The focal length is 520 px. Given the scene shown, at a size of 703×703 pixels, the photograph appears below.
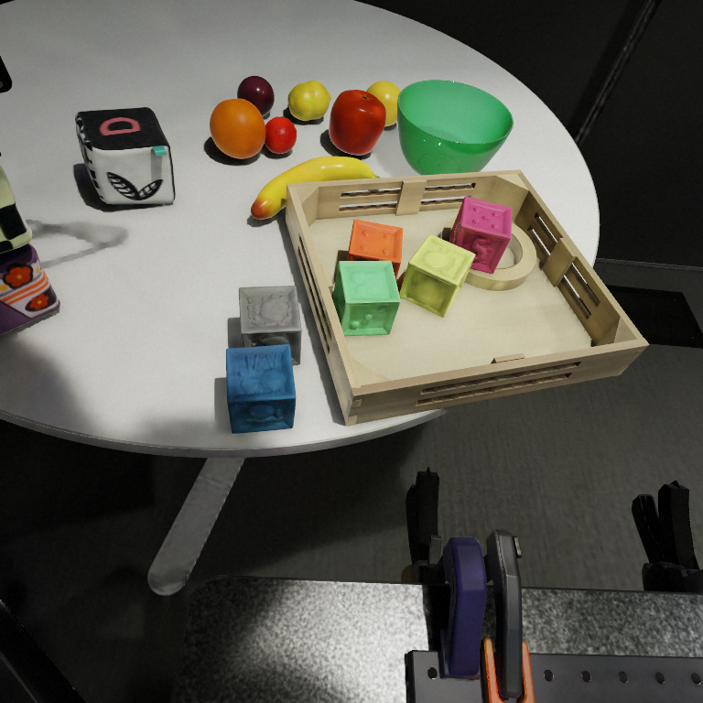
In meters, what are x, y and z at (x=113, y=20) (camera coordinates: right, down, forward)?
(-0.386, -0.538, 0.842)

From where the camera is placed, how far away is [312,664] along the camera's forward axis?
327mm

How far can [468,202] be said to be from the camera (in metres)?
0.554

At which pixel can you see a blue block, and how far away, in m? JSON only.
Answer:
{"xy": [275, 403], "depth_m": 0.418}

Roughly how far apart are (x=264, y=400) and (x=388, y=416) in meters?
0.121

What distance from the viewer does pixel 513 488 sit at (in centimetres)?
123.9

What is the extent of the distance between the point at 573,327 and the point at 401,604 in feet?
1.168

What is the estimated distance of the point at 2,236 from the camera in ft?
1.287

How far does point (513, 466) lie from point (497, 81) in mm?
853

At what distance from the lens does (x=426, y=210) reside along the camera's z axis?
0.649 m

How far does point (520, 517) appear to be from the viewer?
119.9 centimetres

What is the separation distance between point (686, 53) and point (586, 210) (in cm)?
85.5

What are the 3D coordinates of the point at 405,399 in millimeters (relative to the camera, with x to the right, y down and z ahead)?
(46, 42, 449)

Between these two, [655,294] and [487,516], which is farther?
[655,294]

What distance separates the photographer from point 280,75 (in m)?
0.808

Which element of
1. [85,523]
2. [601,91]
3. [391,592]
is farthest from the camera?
[601,91]

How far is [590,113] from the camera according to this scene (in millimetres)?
1370

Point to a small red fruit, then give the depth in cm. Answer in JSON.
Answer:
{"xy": [280, 134], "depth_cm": 65.2}

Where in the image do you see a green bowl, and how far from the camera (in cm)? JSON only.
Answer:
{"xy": [453, 113], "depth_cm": 71.8}

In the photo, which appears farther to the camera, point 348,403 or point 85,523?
point 85,523

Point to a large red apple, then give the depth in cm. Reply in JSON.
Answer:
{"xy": [362, 112], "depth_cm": 64.4}
